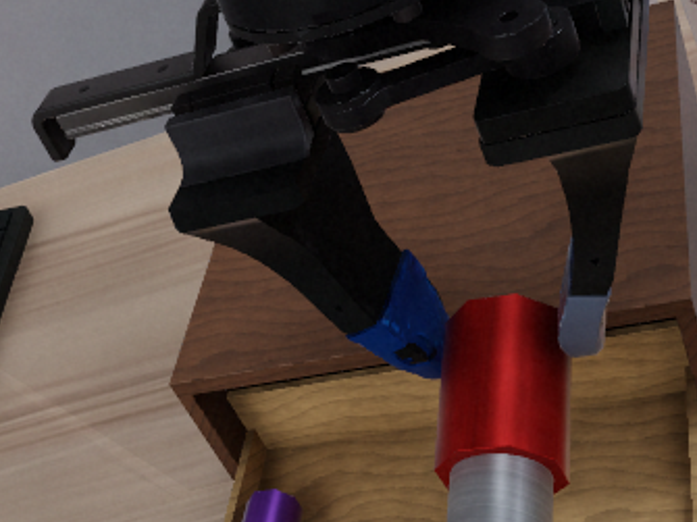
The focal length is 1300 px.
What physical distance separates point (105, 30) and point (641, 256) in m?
0.670

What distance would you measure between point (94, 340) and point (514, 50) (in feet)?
1.462

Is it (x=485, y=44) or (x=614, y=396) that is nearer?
(x=485, y=44)

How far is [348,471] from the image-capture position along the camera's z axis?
0.397 m

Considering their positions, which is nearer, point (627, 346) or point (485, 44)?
point (485, 44)

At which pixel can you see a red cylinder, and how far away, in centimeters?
(512, 421), 27.9 centimeters

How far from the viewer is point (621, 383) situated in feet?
1.227

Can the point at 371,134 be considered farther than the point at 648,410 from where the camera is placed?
Yes

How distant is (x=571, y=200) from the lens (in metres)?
0.261

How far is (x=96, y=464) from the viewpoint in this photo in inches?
22.25

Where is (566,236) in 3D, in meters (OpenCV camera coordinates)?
(0.061, -0.007, 0.366)

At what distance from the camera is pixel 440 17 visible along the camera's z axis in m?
0.238

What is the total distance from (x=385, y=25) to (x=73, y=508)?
36.2cm

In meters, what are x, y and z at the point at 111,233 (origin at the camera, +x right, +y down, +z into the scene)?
(-0.129, -0.015, 0.704)

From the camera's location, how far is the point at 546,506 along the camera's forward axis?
276 millimetres

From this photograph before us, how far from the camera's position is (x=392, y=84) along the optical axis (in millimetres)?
241

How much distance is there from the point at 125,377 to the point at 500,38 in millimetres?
413

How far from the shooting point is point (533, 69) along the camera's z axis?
0.236 meters
